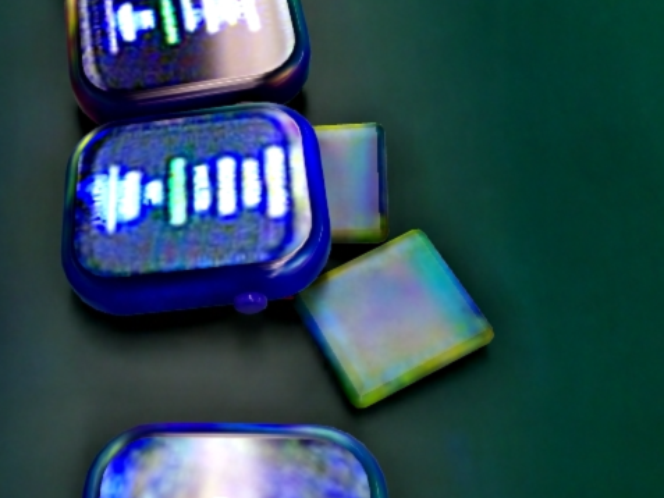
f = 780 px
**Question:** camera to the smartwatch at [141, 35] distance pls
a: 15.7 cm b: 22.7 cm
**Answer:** a

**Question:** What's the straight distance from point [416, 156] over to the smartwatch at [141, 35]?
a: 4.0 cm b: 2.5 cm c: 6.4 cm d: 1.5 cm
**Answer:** c

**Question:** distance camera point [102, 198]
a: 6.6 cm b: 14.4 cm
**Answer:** b

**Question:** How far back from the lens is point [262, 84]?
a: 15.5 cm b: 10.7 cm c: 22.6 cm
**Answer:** a

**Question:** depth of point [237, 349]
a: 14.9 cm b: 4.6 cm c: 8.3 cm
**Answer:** a

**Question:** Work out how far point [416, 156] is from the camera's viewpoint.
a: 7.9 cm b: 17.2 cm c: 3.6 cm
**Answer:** b

